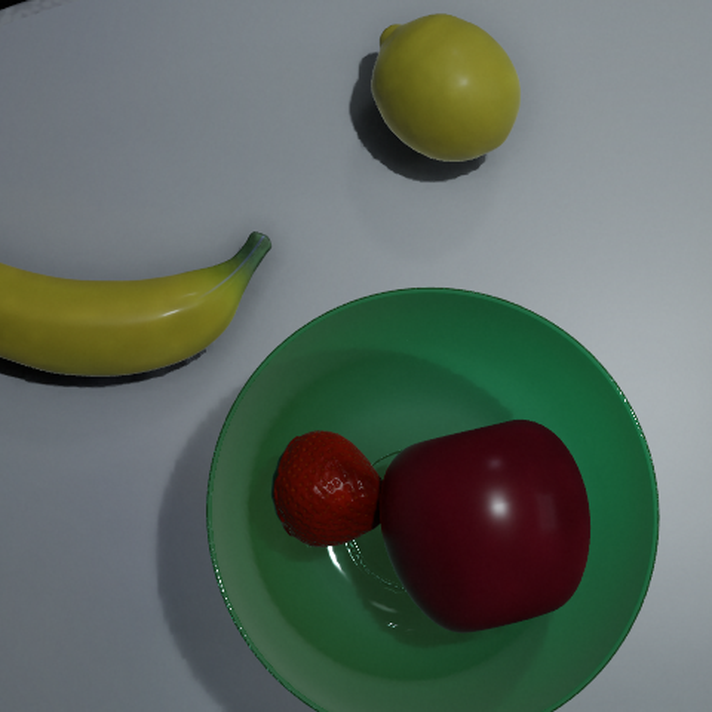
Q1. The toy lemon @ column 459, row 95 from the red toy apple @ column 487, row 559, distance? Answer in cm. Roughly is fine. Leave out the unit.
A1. 17

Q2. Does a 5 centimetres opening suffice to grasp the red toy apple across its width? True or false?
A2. false

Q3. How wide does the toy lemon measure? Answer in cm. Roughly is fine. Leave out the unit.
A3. 6

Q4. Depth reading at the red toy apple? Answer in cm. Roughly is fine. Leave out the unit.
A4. 46

